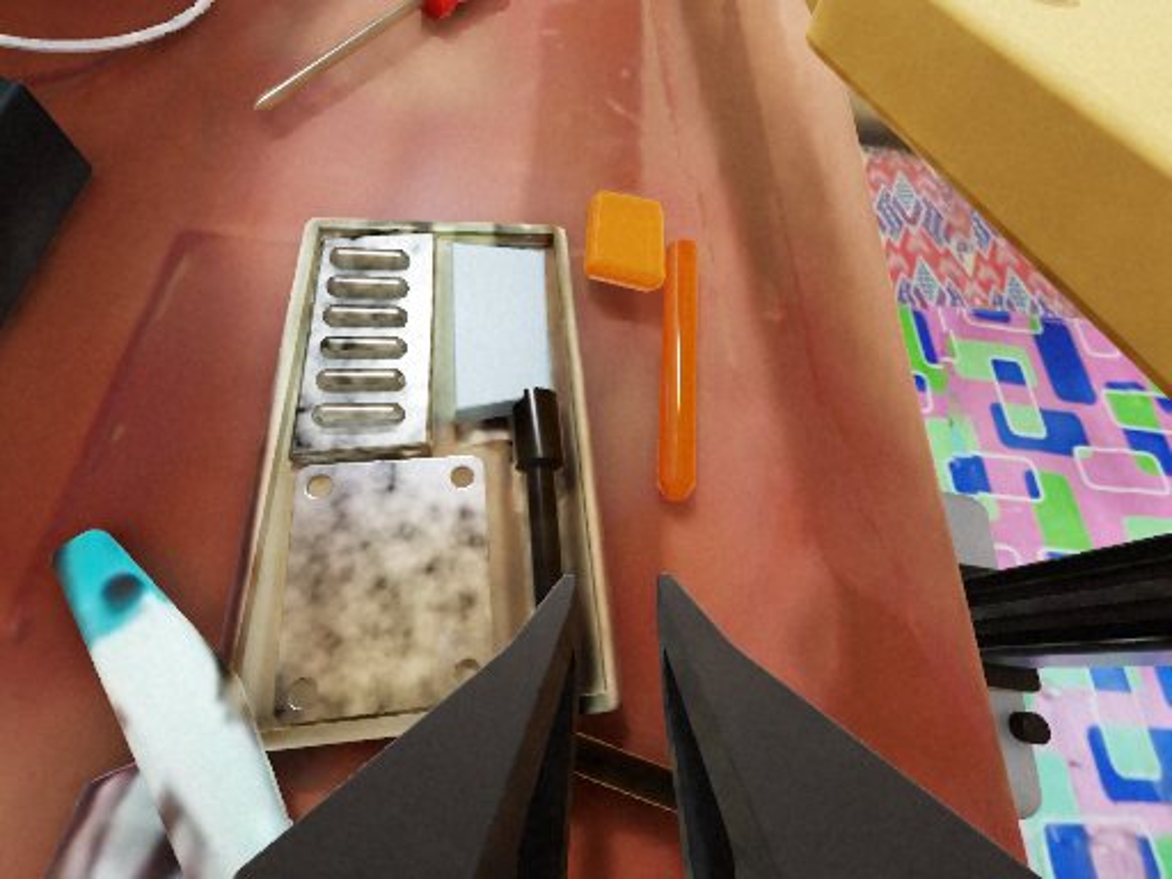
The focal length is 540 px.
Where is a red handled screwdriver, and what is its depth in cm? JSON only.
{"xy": [360, 37], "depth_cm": 22.0}
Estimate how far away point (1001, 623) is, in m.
0.651
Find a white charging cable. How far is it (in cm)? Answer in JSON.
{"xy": [12, 40], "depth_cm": 18.0}
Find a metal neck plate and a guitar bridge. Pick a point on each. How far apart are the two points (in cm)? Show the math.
Metal neck plate: at (351, 550), depth ≈ 14.1 cm
Guitar bridge: at (383, 404), depth ≈ 15.1 cm
Gap in the image plane ≈ 3.9 cm
Depth gap = 15.1 − 14.1 = 1.0 cm
Straight-line distance = √(gap in the image plane² + depth gap²) = √(3.9² + 1.0²) = 4.0 cm
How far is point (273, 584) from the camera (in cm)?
13.7
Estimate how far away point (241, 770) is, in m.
0.112
